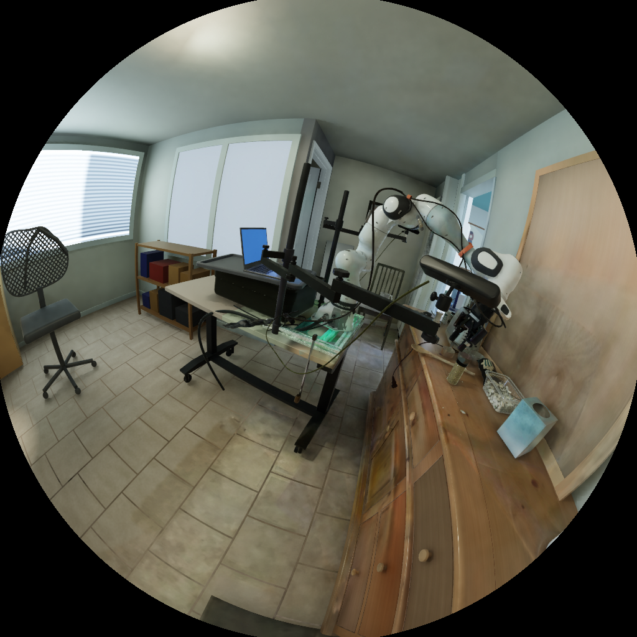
Prompt: Is the cabinet drawer at column 423, row 424 in excess of 90 centimetres from the lens?
Response: No

Prompt: 240 centimetres — is pixel column 427, row 140 closer than that to the camera?
Response: Yes

Prompt: Pixel column 474, row 386 or pixel column 420, row 533: which one is farther away from the camera?
Response: pixel column 474, row 386

Prompt: Please identify which of the blue tissue box at column 527, row 412 and pixel column 493, row 226 is nearest the camera.
Response: The blue tissue box at column 527, row 412 is closer.

Prompt: How far from the blue tissue box at column 527, row 412 is the cabinet drawer at column 423, row 424? A rough figure will do.
Response: About 38 centimetres apart.

Prompt: Judging by depth only, is pixel column 379, row 415 nearer to the viewer than pixel column 297, row 165?
Response: Yes

